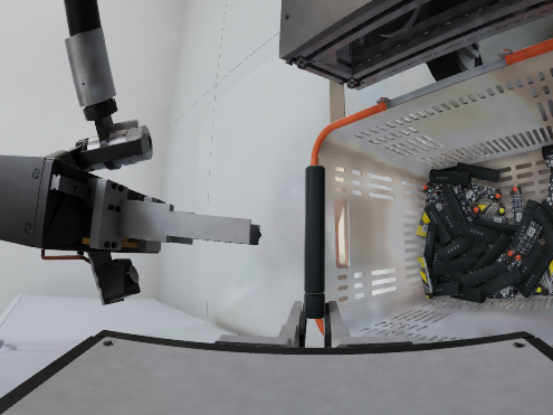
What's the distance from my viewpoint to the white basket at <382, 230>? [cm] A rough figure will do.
Maybe 60 centimeters.
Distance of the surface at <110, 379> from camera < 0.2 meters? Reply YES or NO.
YES
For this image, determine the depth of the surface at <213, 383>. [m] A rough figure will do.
Somewhere near 0.09 meters.
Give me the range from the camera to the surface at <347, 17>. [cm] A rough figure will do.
The depth is 33 centimeters.
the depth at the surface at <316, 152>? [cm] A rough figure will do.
58 centimeters from the camera.
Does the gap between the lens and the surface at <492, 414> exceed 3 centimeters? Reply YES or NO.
YES
